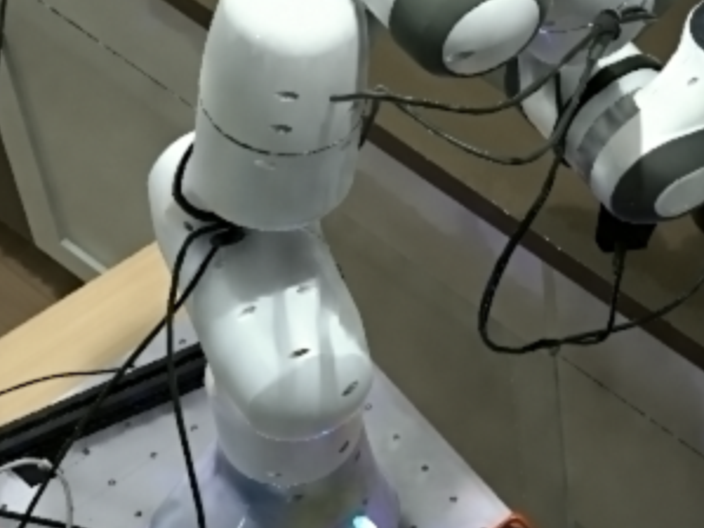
greater camera distance (the spot at (x=632, y=347), the spot at (x=660, y=199)) ... The spot at (x=632, y=347)
viewer distance to the spot at (x=274, y=467) ... 7.4 ft
dist the spot at (x=632, y=347) to the spot at (x=660, y=199) ... 1.4 ft
the spot at (x=177, y=185) depth ... 6.9 ft
